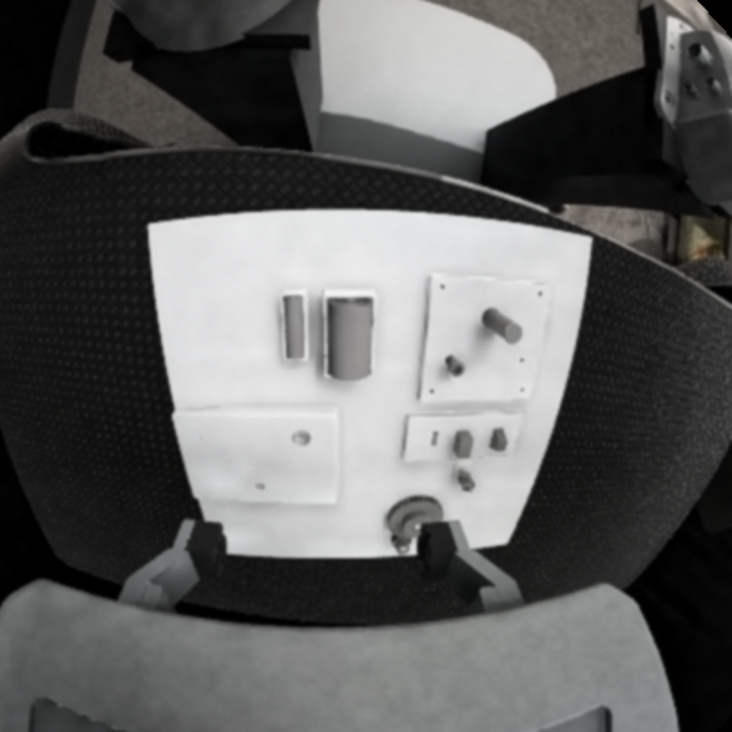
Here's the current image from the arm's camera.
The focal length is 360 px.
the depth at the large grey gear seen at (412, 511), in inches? 14.4 in
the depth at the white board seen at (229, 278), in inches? 10.4 in
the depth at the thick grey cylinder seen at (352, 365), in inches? 10.6 in
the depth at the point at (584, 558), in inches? 19.2 in
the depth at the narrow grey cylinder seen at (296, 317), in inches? 10.5 in
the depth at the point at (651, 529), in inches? 19.5 in
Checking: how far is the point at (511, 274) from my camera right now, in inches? 11.2 in
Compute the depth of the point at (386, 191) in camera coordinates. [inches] 10.1 in
